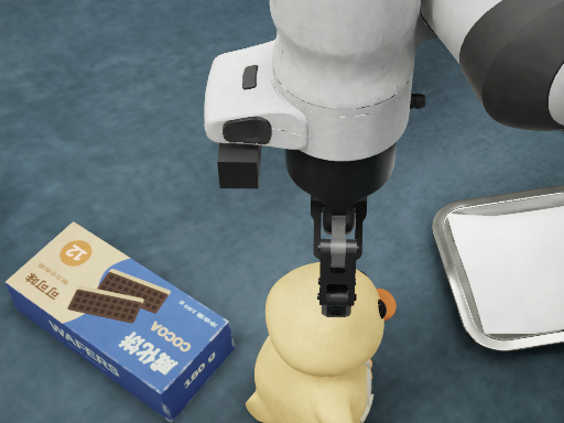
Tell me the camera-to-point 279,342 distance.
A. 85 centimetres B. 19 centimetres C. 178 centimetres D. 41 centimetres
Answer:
A
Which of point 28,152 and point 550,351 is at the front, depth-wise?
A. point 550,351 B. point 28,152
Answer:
A
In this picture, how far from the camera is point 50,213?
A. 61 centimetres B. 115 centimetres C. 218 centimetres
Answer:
B
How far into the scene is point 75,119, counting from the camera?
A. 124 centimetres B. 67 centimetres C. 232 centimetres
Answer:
A
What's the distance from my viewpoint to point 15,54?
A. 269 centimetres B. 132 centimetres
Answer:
B
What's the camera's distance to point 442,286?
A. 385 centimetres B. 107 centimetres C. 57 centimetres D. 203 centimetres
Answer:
B
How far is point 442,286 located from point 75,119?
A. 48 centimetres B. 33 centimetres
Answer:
A
